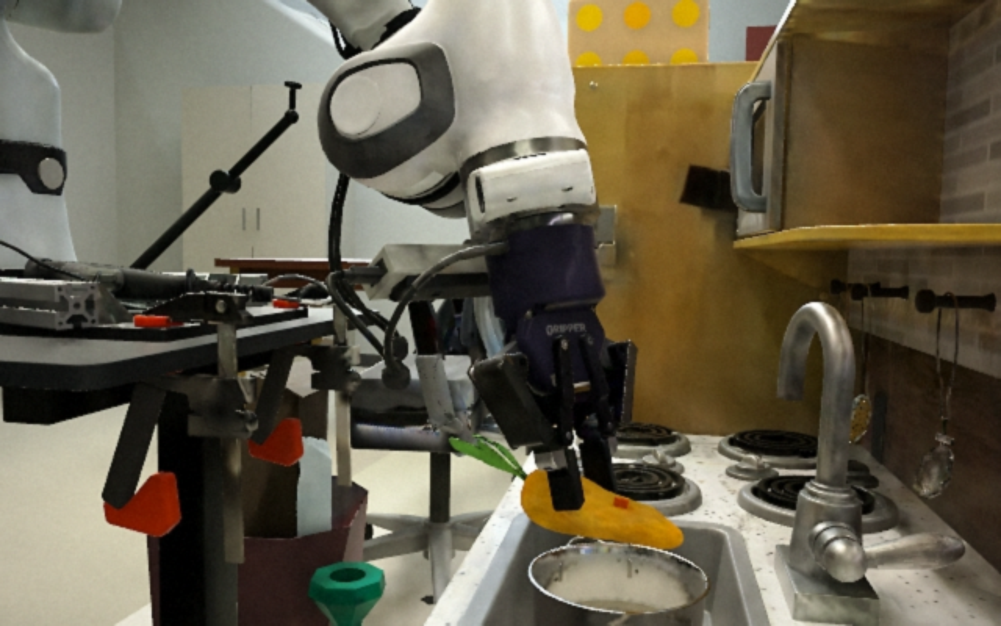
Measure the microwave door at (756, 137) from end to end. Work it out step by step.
Real size ≈ 15.8 cm
Endpoints: (753, 234), (759, 73)
Apparent size = √((759 − 753)² + (234 − 73)²) = 161 px
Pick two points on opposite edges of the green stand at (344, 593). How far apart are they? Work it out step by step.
Real size ≈ 13.0 cm
Endpoints: (308, 593), (383, 593)
Apparent size = 383 − 308 = 75 px
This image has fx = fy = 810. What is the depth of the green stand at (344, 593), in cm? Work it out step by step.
Distance from the camera = focal length × real size / apparent size = 810 × 13.0 / 75 = 140.4 cm
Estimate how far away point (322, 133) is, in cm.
55.5
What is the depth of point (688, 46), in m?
1.037
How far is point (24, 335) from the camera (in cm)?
75.8
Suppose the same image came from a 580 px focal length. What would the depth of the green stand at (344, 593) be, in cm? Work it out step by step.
Distance from the camera = focal length × real size / apparent size = 580 × 13.0 / 75 = 100.5 cm
